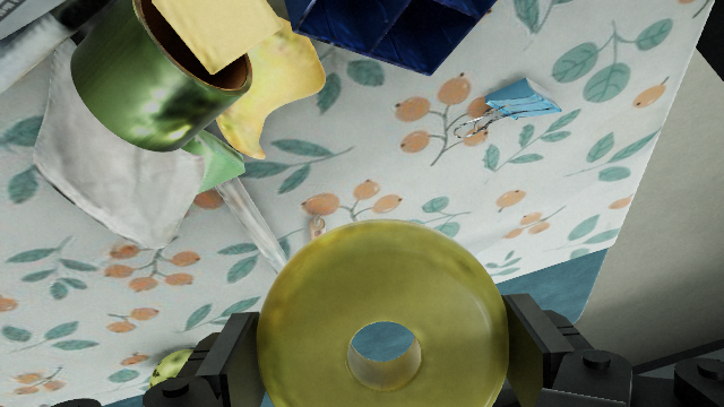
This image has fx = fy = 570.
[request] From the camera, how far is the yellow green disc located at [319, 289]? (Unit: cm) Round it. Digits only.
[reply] 14
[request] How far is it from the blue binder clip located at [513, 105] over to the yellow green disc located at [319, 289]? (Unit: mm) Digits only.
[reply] 243
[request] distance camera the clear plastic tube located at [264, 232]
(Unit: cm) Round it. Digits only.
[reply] 39
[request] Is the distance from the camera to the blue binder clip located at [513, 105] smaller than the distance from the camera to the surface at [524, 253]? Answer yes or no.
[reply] yes
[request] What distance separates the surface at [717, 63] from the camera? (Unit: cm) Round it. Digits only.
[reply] 56
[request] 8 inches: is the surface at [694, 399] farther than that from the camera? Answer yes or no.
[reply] no
